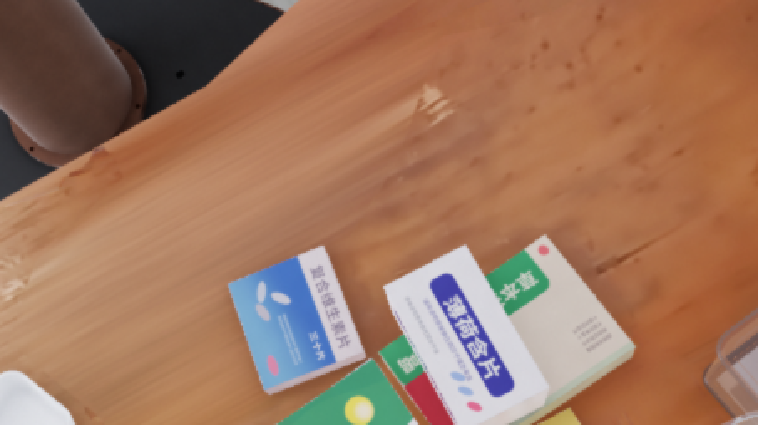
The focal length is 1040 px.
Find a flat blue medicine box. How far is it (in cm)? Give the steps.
Position in the image: (312, 318)
Edges: (274, 265), (316, 376)
Apparent size = √((316 - 274)² + (376 - 265)²) = 119 px
Real size ≈ 9.0 cm
Distance from the camera = focal length · real size / apparent size = 1040 · 9.0 / 119 = 78.7 cm
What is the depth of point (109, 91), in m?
1.314
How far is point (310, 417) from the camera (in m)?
0.676
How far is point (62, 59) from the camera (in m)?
1.193
